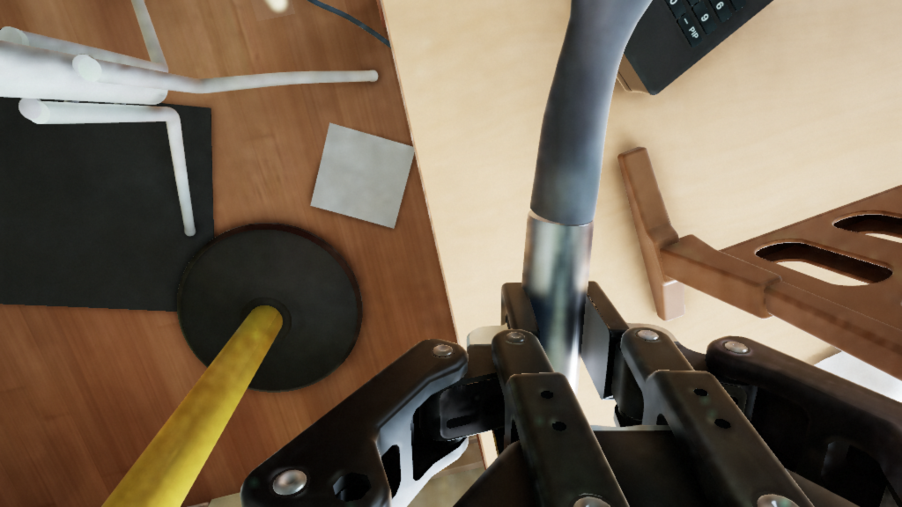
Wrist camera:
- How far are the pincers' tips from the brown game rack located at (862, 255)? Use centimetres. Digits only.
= 11.4
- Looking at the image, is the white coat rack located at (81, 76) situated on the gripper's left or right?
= left
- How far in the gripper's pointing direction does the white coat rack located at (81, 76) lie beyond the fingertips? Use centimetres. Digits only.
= 26.5
